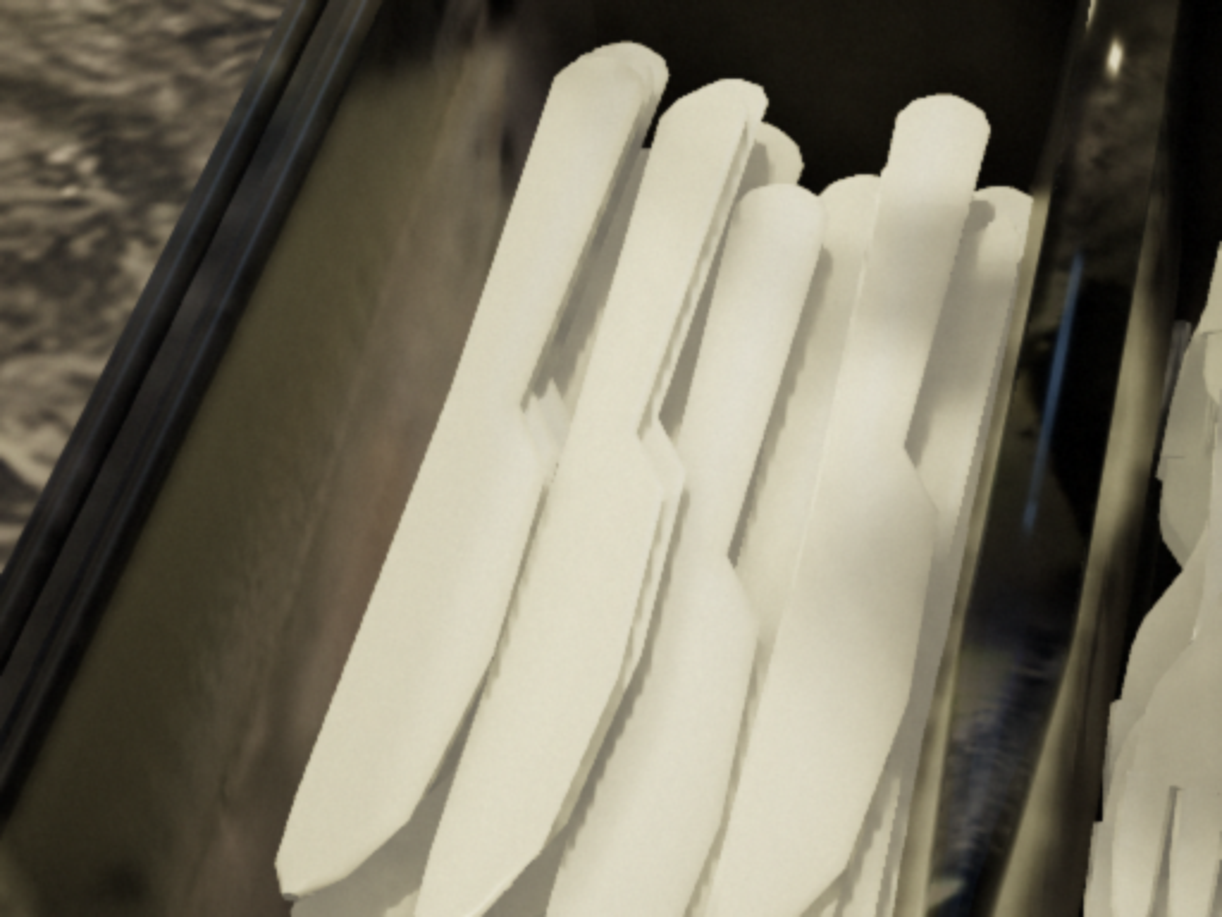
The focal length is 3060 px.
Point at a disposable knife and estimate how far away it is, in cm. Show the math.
Pixel: (869, 595)
Edge pixels: (816, 501), (935, 528)
Span in the image = √((935 − 816)² + (528 − 501)²) = 122 px
Real span ≈ 1.5 cm
Depth = focal length × real span ÷ span in the image = 3060 × 1.5 ÷ 122 = 37.6 cm
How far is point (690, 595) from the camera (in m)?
0.37
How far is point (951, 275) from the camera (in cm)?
41.8
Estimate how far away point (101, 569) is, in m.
0.31
